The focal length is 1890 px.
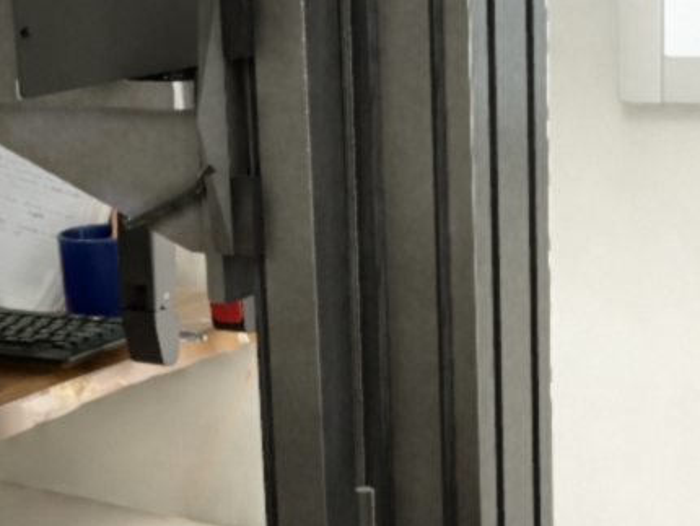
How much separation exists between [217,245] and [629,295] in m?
0.738

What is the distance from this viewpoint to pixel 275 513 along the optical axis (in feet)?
3.463

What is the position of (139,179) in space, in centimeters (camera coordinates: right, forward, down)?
(-11.9, 106.7, -4.7)

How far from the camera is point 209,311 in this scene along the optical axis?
1.868 m

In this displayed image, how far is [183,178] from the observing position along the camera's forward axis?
104.9 cm

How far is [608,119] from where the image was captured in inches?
65.85

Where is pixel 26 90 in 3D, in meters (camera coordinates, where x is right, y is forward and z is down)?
(-0.168, 0.977, -0.090)

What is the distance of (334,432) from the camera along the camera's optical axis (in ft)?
3.389

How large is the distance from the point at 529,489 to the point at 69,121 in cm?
33.5

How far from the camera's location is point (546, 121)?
103.2cm

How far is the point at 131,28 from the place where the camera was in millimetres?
1042

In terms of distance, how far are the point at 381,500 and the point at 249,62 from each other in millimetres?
251

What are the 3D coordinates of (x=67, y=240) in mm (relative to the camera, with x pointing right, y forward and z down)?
(-271, 1810, -22)

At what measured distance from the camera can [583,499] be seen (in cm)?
176.2

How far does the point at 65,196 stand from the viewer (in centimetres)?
193.6
